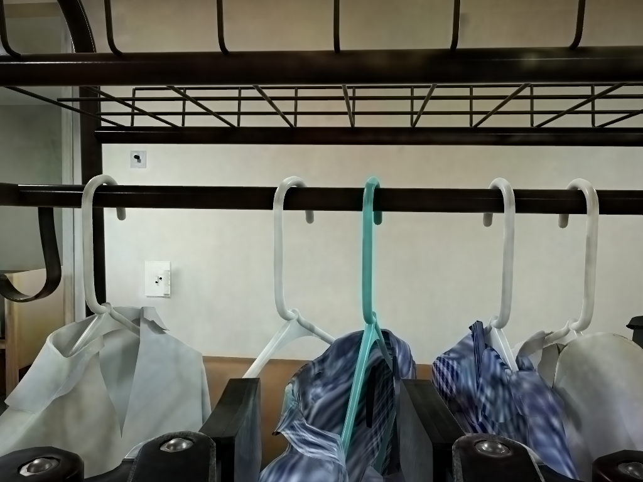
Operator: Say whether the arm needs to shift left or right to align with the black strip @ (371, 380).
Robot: right
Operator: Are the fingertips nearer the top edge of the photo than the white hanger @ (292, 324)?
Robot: no
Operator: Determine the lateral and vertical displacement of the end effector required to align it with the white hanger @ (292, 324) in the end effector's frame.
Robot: left by 23mm / down by 23mm
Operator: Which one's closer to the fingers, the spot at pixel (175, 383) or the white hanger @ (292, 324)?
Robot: the white hanger @ (292, 324)
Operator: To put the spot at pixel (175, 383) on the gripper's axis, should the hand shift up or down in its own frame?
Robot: down
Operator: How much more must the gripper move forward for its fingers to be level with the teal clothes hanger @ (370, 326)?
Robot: 222mm
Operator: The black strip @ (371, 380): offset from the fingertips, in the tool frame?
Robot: right by 47mm / down by 105mm / forward by 364mm
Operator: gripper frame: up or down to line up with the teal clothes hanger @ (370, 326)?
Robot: down
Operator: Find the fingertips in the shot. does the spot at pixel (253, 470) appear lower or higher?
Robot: lower
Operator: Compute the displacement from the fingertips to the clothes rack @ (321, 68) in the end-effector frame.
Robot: left by 2mm / up by 124mm / forward by 122mm
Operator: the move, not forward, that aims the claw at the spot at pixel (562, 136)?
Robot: right by 208mm / up by 126mm
